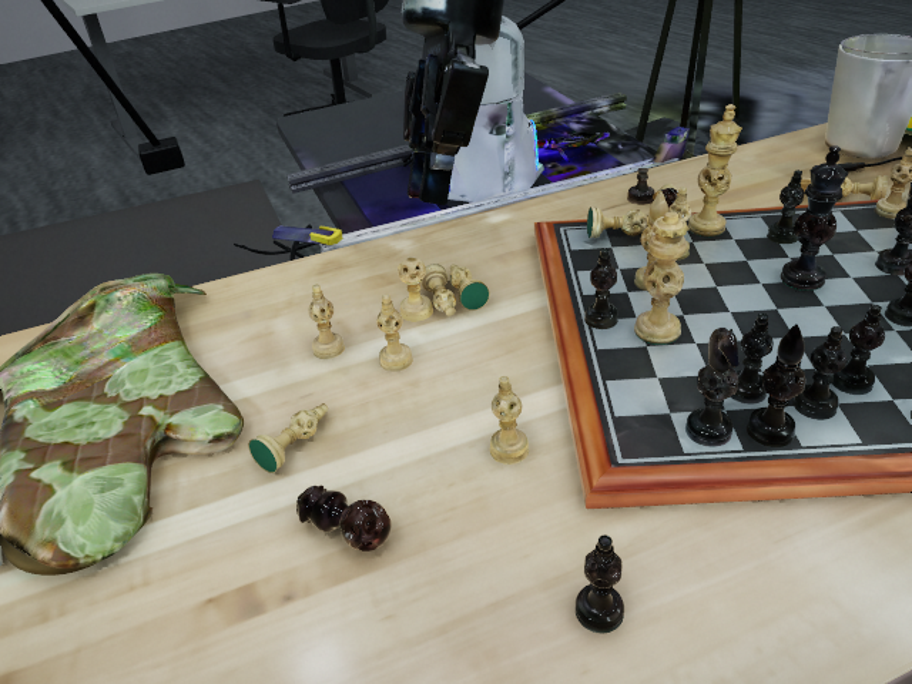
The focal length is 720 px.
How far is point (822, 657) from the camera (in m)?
0.39
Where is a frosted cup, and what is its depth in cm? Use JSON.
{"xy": [857, 46], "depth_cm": 86.4}
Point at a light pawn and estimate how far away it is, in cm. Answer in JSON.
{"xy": [395, 358], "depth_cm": 61.0}
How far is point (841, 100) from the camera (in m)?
0.85
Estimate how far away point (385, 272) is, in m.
0.74
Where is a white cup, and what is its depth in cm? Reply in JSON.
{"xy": [857, 109], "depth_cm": 83.6}
